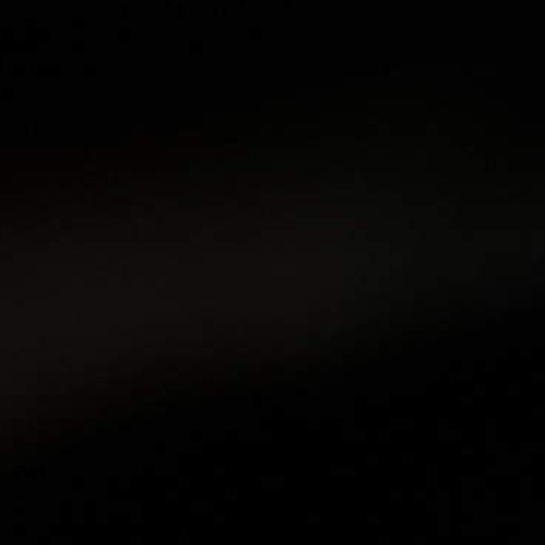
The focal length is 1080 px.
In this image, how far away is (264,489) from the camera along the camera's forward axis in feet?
1.948

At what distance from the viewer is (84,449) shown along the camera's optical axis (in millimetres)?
511

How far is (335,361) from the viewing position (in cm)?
52.8

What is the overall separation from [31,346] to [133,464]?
0.369 feet

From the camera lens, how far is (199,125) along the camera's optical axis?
392mm

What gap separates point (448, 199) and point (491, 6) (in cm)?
9.7

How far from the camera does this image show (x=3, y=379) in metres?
0.455

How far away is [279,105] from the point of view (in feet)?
1.305

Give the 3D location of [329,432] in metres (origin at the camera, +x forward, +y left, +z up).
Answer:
(0.573, -0.030, -0.085)

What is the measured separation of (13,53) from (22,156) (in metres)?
0.043

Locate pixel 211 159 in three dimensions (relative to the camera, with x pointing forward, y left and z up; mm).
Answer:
(406, 23, 42)

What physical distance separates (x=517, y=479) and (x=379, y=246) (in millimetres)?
279

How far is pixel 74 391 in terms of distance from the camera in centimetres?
47.7

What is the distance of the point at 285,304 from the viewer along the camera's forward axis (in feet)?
1.585

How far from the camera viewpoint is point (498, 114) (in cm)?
44.1

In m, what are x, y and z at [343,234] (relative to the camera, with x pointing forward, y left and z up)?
(0.463, -0.030, 0.016)
